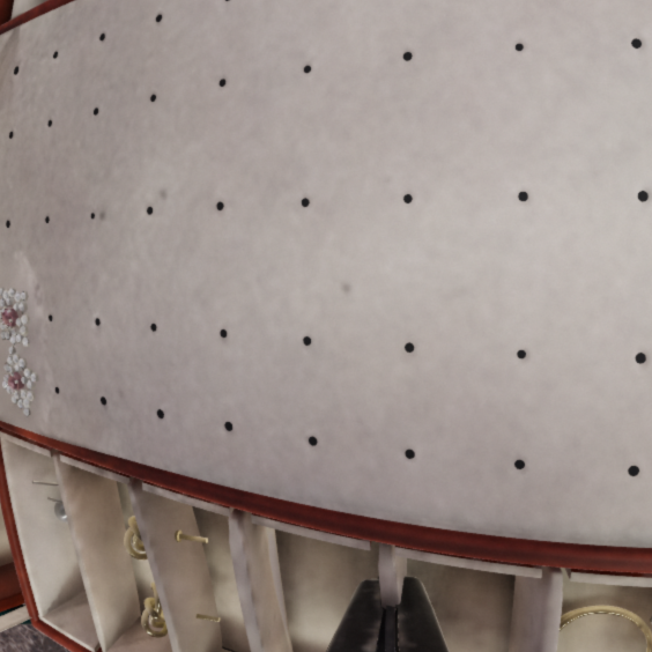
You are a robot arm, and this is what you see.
To point right at the crystal cluster earring at column 13, row 360, I need to shift 0.08 metres left and 0.03 metres up.
The small earring at column 8, row 315 is positioned to the gripper's left.
Measured along the approach axis, the fingertips are short of the small earring at column 8, row 315 by 0.03 metres.
The picture puts the crystal cluster earring at column 13, row 360 at a depth of 0.10 metres.
To point straight at the small earring at column 8, row 315, the robot's hand shifts in its camera picture up.
